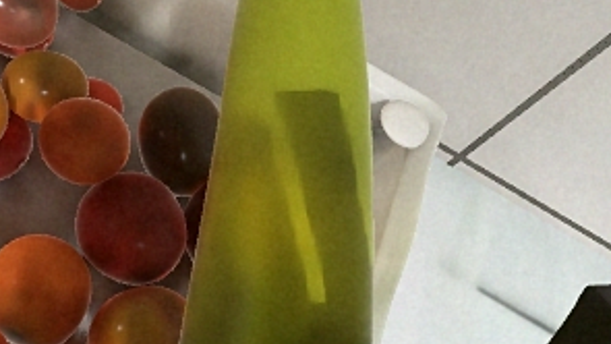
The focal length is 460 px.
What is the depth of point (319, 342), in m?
0.129
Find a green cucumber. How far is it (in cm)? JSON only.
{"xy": [280, 318], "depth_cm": 12.9}
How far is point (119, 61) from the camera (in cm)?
43.2
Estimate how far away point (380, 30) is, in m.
0.442
